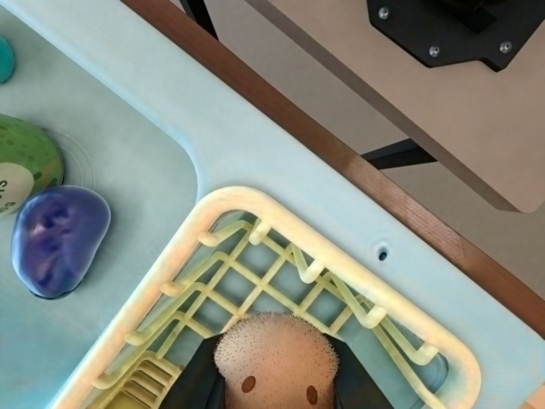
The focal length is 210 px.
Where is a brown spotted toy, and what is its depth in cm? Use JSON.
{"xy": [296, 373], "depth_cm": 6.9}
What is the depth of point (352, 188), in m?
0.083
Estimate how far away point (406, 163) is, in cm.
37.8
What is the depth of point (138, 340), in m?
0.082
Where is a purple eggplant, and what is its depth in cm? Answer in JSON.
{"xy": [49, 230], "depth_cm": 10.5}
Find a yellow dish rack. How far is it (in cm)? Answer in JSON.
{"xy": [463, 391], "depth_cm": 8.2}
